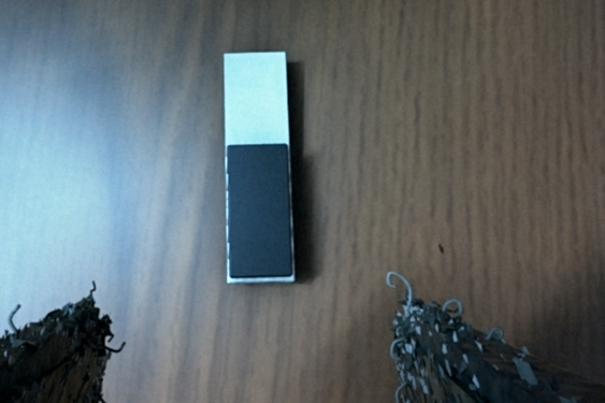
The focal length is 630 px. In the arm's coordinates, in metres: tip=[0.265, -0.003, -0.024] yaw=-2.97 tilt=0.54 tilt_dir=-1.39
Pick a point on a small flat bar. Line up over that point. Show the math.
Small flat bar: pixel (253, 158)
Going straight down, the gripper lands at: (255, 323)
Gap right in the picture ~ -0.001 m
Gap up in the picture ~ 0.041 m
Picture right, in the arm's axes = (cos(yaw), sin(yaw)) = (cos(-2.97), sin(-2.97)) = (-0.985, -0.171)
Picture up, in the arm's axes = (-sin(yaw), cos(yaw)) = (0.171, -0.985)
Move = gap right * picture right + gap up * picture up = -0.001 * (-0.985, -0.171) + 0.041 * (0.171, -0.985) = (0.008, -0.040) m
Goal = tip + move = (0.265, -0.003) + (0.008, -0.040) = (0.273, -0.043) m
Distance to move = sqrt(0.008**2 + (-0.040)**2) = 0.041 m
Lined up before the move (within 0.02 m)? 0.041 >= 0.02, so no
